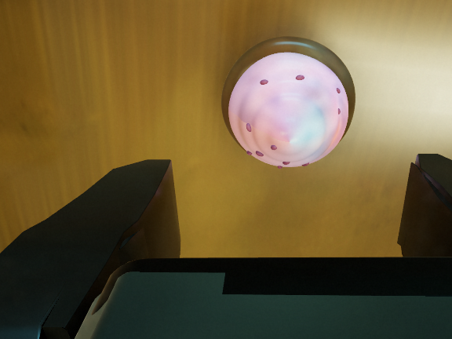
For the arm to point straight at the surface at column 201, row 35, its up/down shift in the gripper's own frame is 2.0 centimetres up.
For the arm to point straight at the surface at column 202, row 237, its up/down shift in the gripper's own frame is 8.8 centimetres down.
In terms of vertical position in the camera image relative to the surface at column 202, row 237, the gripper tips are further up.
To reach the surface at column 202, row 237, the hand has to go left.
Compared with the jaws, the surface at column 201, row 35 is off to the left.
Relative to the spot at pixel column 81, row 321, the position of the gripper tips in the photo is higher.
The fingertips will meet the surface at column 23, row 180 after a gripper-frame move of 13.1 centimetres left, 5.2 centimetres down and 9.3 centimetres forward.
